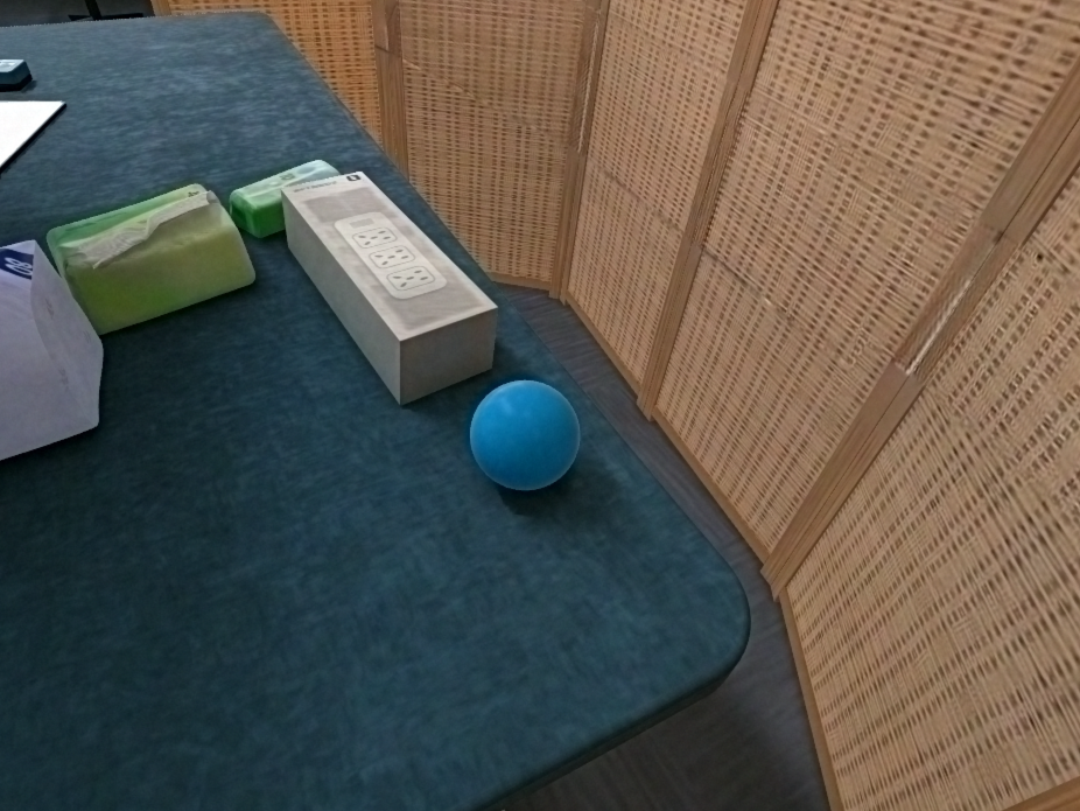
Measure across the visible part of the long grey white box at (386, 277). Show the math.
Actual size ≈ 10.0 cm
Edge pixels: (335, 314), (434, 244)
Size in pixels = √((434 - 335)² + (314 - 244)²) = 121 px
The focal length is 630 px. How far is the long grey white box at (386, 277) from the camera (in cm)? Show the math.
Distance from the camera = focal length × actual size / size in pixels = 630 × 10.0 / 121 = 52.1 cm
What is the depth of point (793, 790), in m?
0.96
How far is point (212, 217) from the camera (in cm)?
51.6
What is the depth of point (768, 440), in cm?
113.3
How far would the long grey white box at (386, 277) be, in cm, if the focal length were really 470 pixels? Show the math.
Distance from the camera = focal length × actual size / size in pixels = 470 × 10.0 / 121 = 38.8 cm
